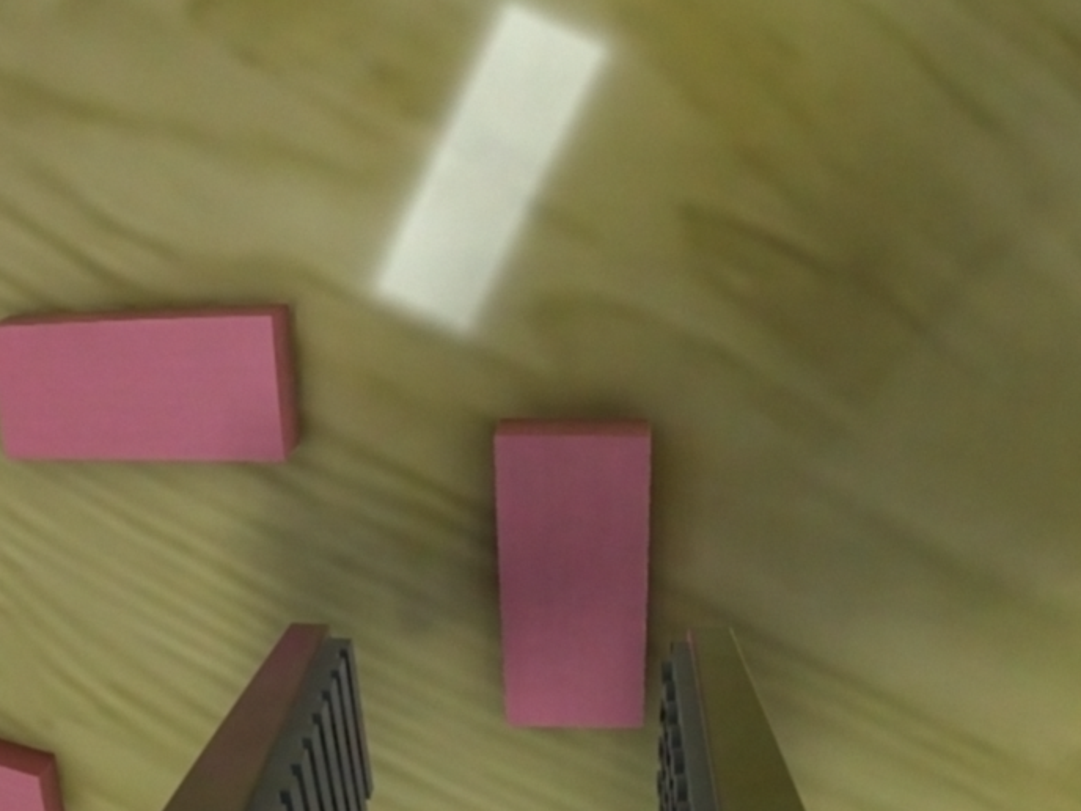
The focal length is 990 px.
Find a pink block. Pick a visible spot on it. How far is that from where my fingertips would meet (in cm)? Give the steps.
Where the fingertips would meet: pixel (508, 724), depth ≈ 11.1 cm
Pink block: pixel (577, 541), depth ≈ 13.1 cm
Forward = object depth - fingertip depth = 13.1 - 11.1 = 2.0 cm
Right of the fingertips ≈ 0.8 cm
Down from the fingertips ≈ -2.0 cm
Total distance = √(forward² + right² + down²) = √(2.0² + 0.8² + (-2.0)²) = 2.9 cm
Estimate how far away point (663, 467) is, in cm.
13.5
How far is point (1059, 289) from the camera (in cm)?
12.5
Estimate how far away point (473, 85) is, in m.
0.117
